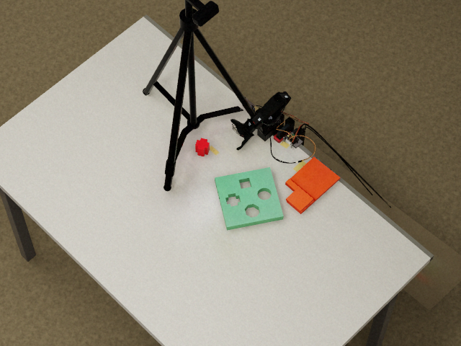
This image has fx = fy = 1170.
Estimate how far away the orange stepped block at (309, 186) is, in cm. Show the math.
Actual size ≈ 10.6 cm
Edge pixels: (297, 172), (319, 197)
Apparent size = √((319 − 297)² + (197 − 172)²) = 33 px
Depth = focal length × actual size ÷ apparent size = 1170 × 10.6 ÷ 33 = 375.8 cm
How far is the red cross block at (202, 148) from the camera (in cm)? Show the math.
Actual size ≈ 5.6 cm
Edge pixels: (202, 138), (202, 156)
Apparent size = 156 − 138 = 18 px
Depth = focal length × actual size ÷ apparent size = 1170 × 5.6 ÷ 18 = 364.0 cm
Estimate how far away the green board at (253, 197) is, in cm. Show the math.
Actual size ≈ 17.4 cm
Edge pixels: (220, 204), (277, 193)
Apparent size = √((277 − 220)² + (204 − 193)²) = 58 px
Depth = focal length × actual size ÷ apparent size = 1170 × 17.4 ÷ 58 = 351.0 cm
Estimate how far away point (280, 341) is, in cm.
329.3
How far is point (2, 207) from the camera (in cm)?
432.3
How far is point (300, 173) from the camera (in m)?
3.55
